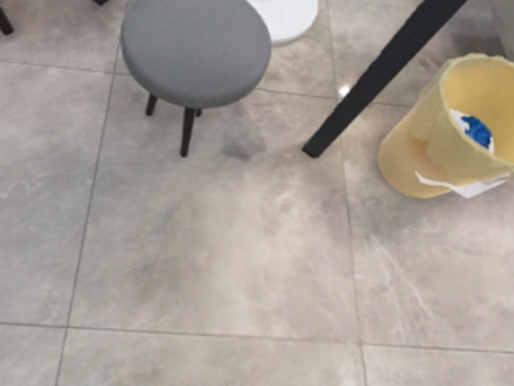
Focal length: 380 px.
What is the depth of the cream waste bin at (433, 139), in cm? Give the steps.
Real span ~ 25.1 cm
Edge pixels: (452, 59), (484, 184)
Apparent span = sqrt((484 - 452)**2 + (184 - 59)**2) = 129 px
Distance from the camera = focal length * real span / apparent span = 380 * 25.1 / 129 = 73.9 cm
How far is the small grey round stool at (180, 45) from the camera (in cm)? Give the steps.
Real span ~ 26.9 cm
Edge pixels: (135, 0), (236, 101)
Apparent span = sqrt((236 - 135)**2 + (101 - 0)**2) = 143 px
Distance from the camera = focal length * real span / apparent span = 380 * 26.9 / 143 = 71.5 cm
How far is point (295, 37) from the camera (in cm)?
109.6
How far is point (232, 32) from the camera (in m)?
0.699
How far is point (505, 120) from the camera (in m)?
0.824
